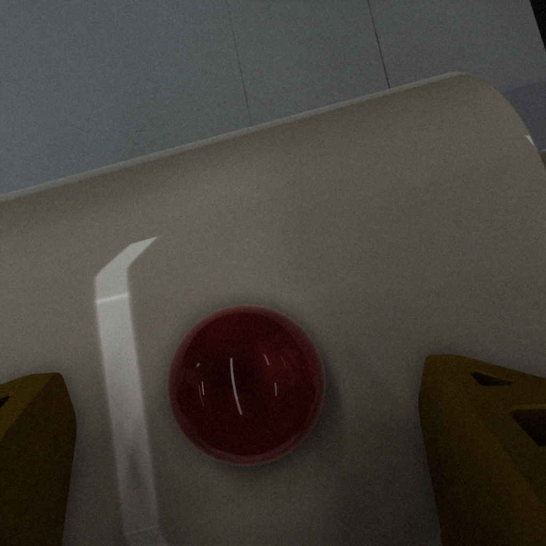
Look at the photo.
Does the camera see pixel (398,178) from a shorter distance than pixel (507,67)? Yes
Which one is more in the foreground, pixel (469,363) or pixel (179,234)? Pixel (469,363)
What's nearer the camera in this picture, pixel (36,255) or pixel (434,56)? Pixel (36,255)
the camera and pixel (399,53) less than 20 cm apart? No
